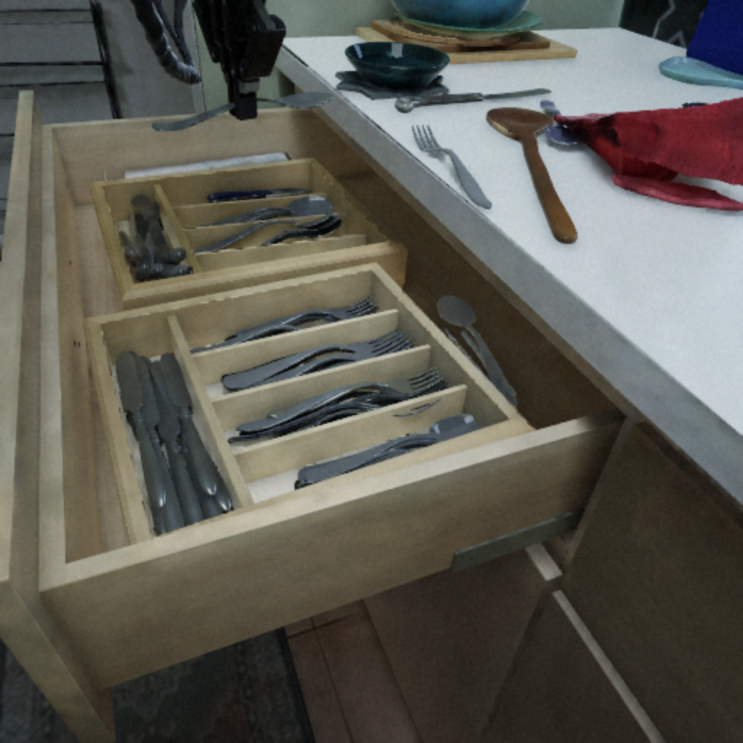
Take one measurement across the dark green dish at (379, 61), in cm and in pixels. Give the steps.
Real span ≈ 10.9 cm
Edges: (352, 66), (446, 66)
Span in the image = 446 - 352 = 94 px
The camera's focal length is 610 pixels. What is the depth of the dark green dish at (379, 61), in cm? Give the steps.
Distance from the camera = focal length × real span / span in the image = 610 × 10.9 / 94 = 70.7 cm
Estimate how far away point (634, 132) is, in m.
0.49
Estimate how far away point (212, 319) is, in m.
0.63
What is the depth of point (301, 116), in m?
0.97
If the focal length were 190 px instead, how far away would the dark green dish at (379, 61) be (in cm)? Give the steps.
Distance from the camera = focal length × real span / span in the image = 190 × 10.9 / 94 = 22.0 cm
